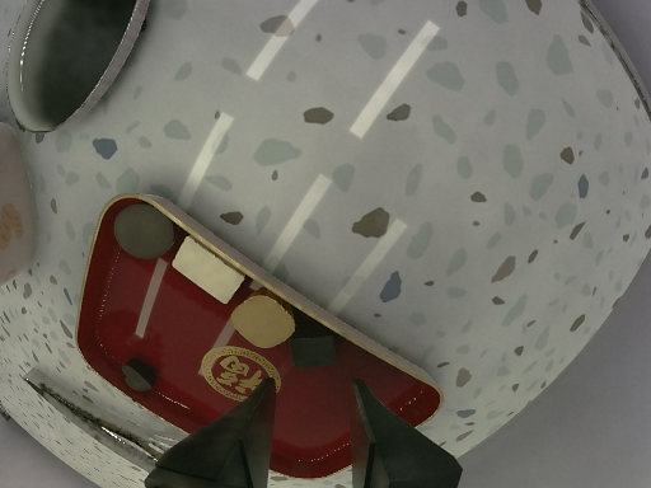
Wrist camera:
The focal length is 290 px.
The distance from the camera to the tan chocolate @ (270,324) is 133 mm.
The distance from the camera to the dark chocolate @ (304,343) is 144 mm.
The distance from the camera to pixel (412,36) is 108 mm.
